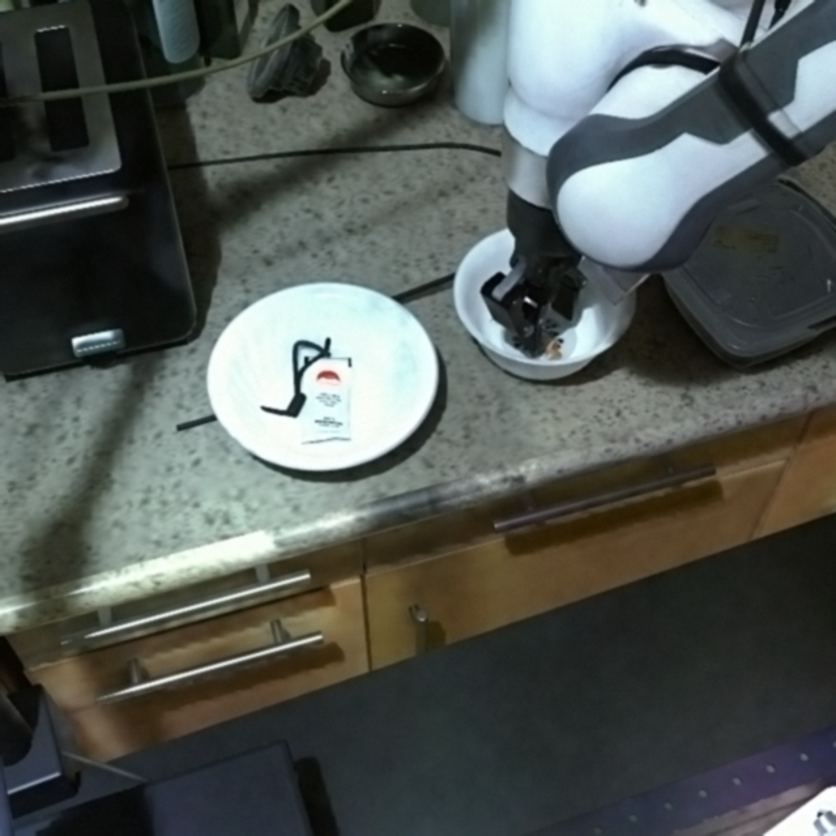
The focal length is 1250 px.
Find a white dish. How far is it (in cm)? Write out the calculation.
Pixel: (395, 369)
Edges: (206, 376), (438, 376)
Size in pixels = 438 - 206 = 232 px
Actual size: about 18.1 cm
Distance = focal length * actual size / size in pixels = 1250 * 18.1 / 232 = 97.5 cm
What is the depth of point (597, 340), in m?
1.027
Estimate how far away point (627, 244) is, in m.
0.703
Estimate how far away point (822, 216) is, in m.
1.050
